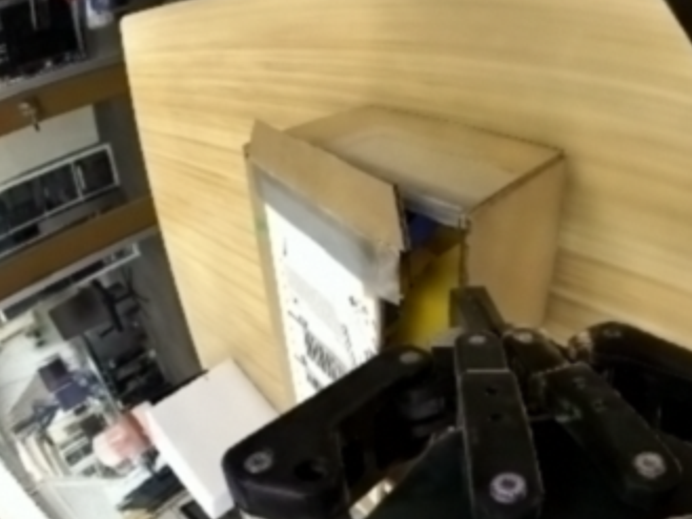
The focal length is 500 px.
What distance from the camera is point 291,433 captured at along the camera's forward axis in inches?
3.69

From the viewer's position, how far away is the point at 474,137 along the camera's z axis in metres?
0.277

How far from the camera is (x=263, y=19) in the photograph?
1.296 ft

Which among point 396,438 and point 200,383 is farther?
point 200,383

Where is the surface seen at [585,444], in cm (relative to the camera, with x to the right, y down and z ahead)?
(4.3, 3.4, 8.0)

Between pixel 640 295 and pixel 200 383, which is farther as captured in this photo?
pixel 200 383

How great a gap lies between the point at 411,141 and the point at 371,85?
9.2cm

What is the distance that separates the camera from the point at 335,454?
8.7 centimetres

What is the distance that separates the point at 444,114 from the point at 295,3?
0.523ft

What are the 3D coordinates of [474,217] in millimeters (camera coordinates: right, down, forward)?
(51, -17, 196)

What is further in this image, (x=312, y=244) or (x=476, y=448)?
(x=312, y=244)

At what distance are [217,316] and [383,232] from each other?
59.4cm

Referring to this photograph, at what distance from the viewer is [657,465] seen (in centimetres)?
6.7

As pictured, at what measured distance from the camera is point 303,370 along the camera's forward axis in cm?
33.3

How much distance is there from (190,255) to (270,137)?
1.655ft

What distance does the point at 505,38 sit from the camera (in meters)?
0.256

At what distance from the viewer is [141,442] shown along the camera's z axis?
0.762 m

